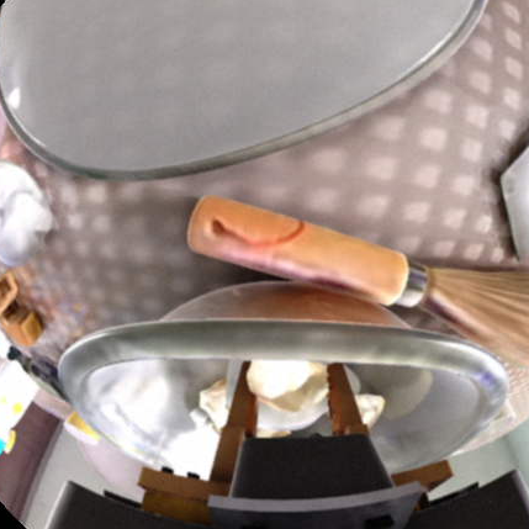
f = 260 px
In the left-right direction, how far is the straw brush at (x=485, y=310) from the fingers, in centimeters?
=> 10 right
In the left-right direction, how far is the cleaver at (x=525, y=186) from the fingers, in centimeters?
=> 14 right
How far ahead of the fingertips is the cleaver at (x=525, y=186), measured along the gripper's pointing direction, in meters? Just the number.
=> 0.03
